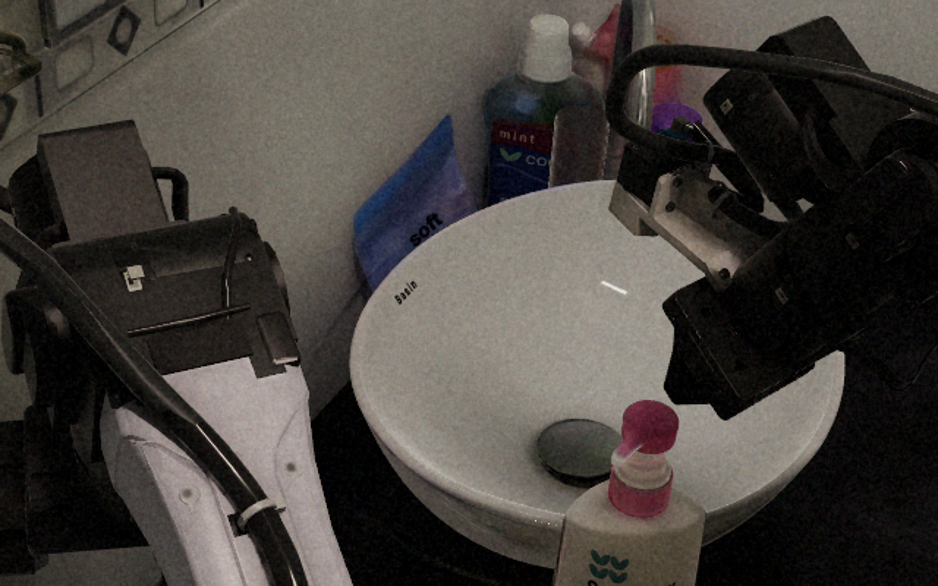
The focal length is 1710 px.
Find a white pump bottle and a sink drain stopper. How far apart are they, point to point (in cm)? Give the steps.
White pump bottle: pixel (638, 548), depth ≈ 98.6 cm
Sink drain stopper: pixel (582, 437), depth ≈ 128.9 cm
Gap in the image plane ≈ 4.1 cm
Depth gap = 128.9 - 98.6 = 30.3 cm
Distance = √(gap in the image plane² + depth gap²) = √(4.1² + 30.3²) = 30.6 cm
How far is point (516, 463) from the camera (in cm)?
126.1
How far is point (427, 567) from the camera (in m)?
1.209
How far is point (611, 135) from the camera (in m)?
1.456
